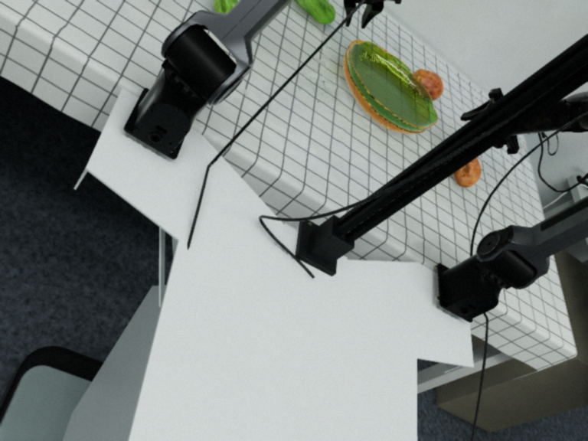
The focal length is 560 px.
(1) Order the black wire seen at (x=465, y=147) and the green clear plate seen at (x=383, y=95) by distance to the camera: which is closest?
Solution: the black wire
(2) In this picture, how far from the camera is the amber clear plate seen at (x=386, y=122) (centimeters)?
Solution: 113.9 centimeters
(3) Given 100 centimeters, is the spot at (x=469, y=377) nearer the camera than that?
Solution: no
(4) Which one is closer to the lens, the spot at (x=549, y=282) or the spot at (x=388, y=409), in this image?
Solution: the spot at (x=388, y=409)
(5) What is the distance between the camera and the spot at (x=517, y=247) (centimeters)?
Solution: 89.3 centimeters
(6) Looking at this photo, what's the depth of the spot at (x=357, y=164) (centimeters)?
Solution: 105.9 centimeters
